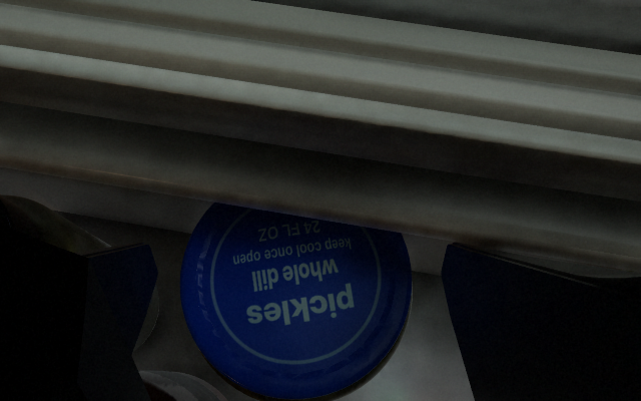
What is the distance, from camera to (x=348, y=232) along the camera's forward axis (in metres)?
0.153

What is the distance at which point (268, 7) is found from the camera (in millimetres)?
81

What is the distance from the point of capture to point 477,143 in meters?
0.074

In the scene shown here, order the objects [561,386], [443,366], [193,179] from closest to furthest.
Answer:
1. [561,386]
2. [193,179]
3. [443,366]

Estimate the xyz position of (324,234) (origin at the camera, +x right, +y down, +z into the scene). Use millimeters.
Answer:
(1, 10, 153)

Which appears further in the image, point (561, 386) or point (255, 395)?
point (255, 395)

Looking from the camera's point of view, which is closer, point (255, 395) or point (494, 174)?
point (494, 174)

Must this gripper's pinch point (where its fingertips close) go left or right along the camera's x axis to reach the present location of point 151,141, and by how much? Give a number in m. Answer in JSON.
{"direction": "left", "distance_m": 0.029}

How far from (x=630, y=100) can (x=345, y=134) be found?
4.1 cm

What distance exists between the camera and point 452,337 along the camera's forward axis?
242 millimetres

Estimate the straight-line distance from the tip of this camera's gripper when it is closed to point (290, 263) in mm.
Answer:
16

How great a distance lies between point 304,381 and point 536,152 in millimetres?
92

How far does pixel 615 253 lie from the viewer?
4.04 inches

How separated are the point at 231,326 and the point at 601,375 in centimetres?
10.1

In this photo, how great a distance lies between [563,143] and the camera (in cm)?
7.2

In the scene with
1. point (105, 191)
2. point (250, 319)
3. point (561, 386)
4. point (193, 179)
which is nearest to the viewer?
point (561, 386)

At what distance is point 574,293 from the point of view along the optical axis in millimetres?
70

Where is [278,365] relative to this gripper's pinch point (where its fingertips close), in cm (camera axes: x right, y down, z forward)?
(-0.6, 3.0, 0.7)

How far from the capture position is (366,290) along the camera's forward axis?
0.485 feet

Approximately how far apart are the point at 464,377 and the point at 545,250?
15.0cm

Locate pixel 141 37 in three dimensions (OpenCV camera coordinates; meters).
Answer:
(-0.027, -0.025, 0.080)

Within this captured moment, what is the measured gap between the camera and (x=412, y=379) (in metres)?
0.236

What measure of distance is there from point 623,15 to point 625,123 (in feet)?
0.049

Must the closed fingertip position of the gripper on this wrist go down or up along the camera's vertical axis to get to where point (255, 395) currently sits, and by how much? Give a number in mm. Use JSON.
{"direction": "down", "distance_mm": 42}

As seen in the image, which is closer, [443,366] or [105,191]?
[105,191]

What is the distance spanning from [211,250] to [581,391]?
0.106m

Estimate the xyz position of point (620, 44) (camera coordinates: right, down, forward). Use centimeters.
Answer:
(4.5, -2.3, 7.8)
